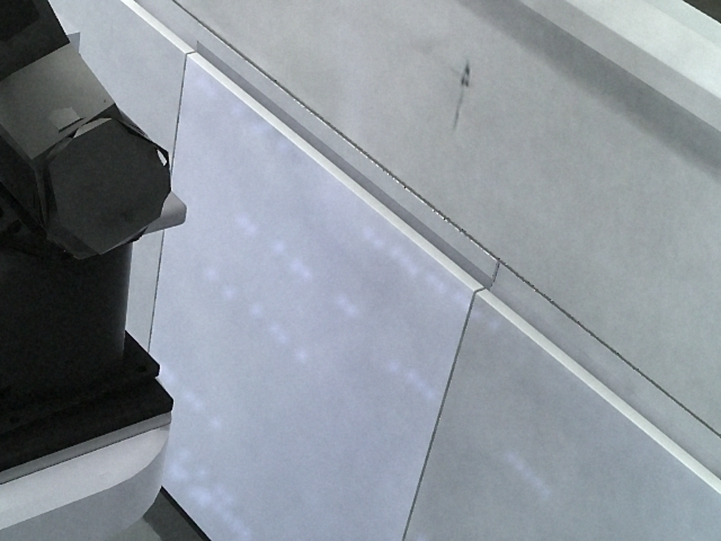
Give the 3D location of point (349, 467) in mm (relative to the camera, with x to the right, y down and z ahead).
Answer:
(-9, 171, 1296)

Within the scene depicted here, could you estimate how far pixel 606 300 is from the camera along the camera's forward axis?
1.023 metres

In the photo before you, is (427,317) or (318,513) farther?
(318,513)

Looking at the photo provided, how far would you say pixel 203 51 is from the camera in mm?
1308

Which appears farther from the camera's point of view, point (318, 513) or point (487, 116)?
point (318, 513)

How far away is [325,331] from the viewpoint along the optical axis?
1267mm

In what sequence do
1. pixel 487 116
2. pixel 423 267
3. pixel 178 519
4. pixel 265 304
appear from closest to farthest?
pixel 487 116
pixel 423 267
pixel 265 304
pixel 178 519

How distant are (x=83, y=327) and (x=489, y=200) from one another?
466 millimetres

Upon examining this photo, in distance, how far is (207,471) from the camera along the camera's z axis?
1.489 metres

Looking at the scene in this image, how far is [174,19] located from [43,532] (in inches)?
29.02

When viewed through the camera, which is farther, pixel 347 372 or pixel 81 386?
pixel 347 372

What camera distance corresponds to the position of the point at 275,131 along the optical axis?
124.0 centimetres

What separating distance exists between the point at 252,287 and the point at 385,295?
0.608 feet

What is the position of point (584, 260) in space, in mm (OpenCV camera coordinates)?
(155, -7, 1029)

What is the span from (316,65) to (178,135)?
211mm

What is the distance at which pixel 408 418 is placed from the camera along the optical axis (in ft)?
3.976

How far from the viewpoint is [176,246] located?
141.3 cm

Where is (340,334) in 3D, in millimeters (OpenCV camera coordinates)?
(-17, 54, 1251)

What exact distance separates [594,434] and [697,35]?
0.968 ft

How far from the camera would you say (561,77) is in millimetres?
997

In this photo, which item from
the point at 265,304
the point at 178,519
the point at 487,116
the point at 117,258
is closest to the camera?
the point at 117,258

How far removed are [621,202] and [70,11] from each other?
674 mm

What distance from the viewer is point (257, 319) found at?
1342 millimetres
